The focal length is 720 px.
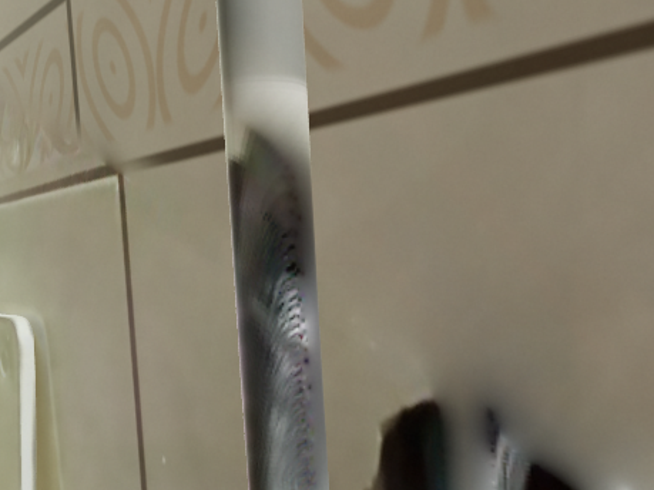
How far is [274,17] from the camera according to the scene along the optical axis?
0.433ft

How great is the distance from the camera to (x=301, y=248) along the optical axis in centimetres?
13.4

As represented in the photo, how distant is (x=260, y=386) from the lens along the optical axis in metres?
0.132

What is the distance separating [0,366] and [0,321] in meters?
0.027

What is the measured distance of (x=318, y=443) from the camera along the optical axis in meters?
0.135

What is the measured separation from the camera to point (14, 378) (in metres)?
0.409

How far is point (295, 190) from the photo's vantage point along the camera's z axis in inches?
5.24

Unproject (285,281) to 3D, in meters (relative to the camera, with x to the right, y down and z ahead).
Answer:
(-0.007, 0.007, 0.132)

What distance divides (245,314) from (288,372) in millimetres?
13

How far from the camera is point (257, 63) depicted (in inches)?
5.17

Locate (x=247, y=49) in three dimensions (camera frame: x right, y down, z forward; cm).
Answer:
(-1.4, -3.4, 13.2)

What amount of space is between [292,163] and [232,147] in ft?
0.037

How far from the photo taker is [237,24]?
0.434ft

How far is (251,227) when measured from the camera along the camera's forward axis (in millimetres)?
132

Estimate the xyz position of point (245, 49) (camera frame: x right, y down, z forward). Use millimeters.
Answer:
(-14, -34, 132)

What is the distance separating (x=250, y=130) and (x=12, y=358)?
0.337 metres
